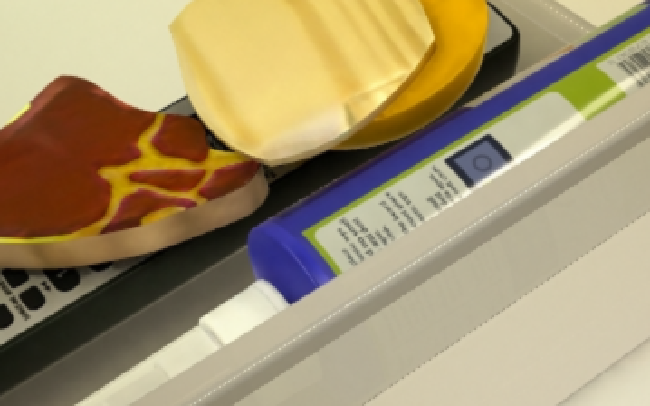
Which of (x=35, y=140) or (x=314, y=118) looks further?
(x=35, y=140)

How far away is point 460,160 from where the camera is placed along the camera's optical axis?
28.6 centimetres

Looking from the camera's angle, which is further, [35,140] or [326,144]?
[35,140]

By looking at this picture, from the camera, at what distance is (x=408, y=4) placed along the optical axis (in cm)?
32.5

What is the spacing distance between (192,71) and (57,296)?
0.07 m

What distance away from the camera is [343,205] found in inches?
11.06

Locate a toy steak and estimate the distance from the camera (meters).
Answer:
(156, 178), 0.311 meters

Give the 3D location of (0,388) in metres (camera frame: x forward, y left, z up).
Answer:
(0.306, 0.081, -0.046)

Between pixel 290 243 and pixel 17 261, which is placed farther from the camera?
pixel 17 261

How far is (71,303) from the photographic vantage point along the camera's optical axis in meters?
0.31

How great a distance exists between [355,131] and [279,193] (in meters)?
0.04

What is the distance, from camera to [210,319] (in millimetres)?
279

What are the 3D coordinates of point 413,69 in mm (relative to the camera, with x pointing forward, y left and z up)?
(310, -23, 34)

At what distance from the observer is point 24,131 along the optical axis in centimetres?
33.6

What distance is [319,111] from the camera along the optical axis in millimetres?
308

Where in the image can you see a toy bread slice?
(319, 73)

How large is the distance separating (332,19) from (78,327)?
10.6cm

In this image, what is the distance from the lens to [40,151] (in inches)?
12.91

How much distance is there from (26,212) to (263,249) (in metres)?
0.07
